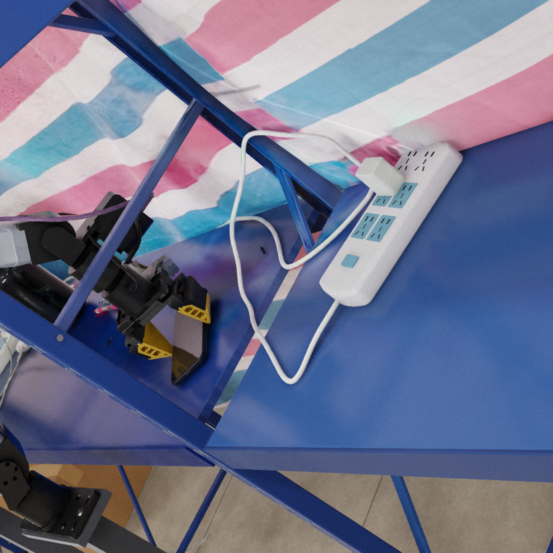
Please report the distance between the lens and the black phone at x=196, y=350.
around 1.40 meters
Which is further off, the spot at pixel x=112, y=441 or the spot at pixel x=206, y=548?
the spot at pixel x=206, y=548
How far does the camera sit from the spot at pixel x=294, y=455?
around 1.10 meters
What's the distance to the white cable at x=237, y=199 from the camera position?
around 1.35 meters
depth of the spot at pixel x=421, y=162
around 1.18 meters
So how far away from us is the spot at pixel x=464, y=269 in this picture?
around 1.04 meters
